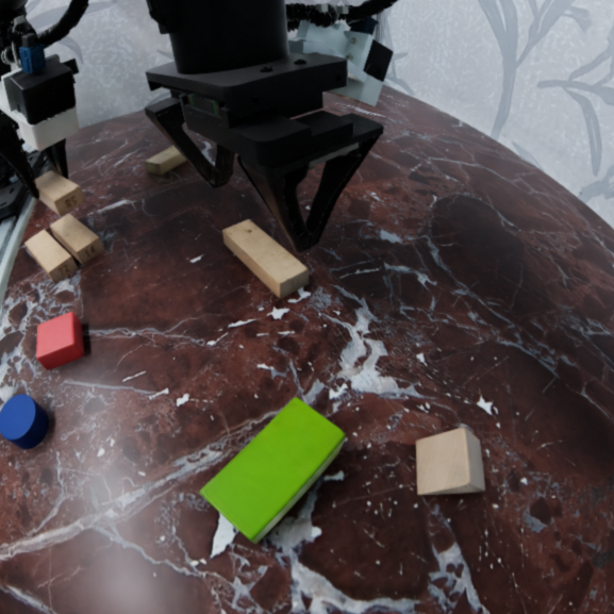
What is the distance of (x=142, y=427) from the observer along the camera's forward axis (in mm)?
164

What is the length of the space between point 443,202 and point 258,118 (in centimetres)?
26.2

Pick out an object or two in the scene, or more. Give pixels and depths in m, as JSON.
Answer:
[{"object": "plain wood block", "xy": [78, 234], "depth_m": 0.253}, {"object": "green block", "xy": [285, 465], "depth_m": 0.131}, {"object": "red block", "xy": [66, 335], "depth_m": 0.182}, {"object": "blue round block", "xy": [27, 424], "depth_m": 0.140}]

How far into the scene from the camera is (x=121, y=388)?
17.8 centimetres

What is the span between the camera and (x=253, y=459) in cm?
13.2

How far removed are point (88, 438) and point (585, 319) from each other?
37.4 centimetres

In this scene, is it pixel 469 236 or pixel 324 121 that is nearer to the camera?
pixel 324 121

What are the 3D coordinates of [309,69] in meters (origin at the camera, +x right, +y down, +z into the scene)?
(0.004, -0.098, 0.121)

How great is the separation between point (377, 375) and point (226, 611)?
0.147 metres

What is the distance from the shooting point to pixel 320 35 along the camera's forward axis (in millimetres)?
160

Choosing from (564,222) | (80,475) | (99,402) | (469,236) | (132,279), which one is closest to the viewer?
(80,475)

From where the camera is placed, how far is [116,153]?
404 millimetres

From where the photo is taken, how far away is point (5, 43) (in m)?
0.119

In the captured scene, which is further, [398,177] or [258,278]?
[398,177]

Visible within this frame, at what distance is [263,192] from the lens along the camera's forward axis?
0.475 feet

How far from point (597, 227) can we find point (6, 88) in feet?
1.961

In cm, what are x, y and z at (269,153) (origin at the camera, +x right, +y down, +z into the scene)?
(-1.2, -5.4, 11.5)

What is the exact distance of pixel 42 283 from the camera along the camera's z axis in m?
0.232
